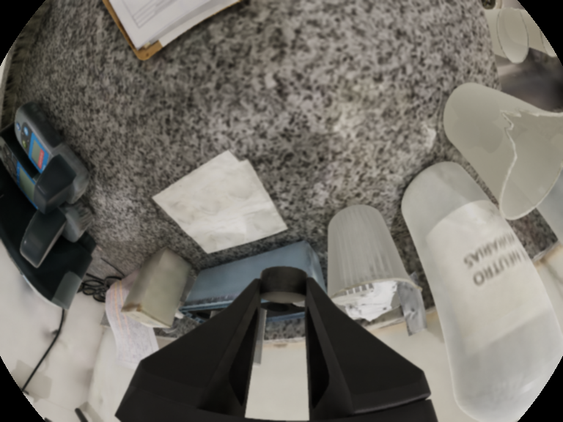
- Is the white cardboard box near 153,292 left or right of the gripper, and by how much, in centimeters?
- Probably 16.6 cm to the left.
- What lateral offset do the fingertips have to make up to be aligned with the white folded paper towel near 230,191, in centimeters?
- 5.3 cm to the left, more or less.
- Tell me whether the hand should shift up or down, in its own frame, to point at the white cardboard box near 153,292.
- In the gripper's frame, pointing straight at the white cardboard box near 153,292 requires the gripper to move down.
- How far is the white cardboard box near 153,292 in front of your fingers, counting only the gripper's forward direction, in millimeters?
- 80 mm more.
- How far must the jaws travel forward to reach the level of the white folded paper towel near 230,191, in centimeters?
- The white folded paper towel near 230,191 is 10.8 cm ahead.
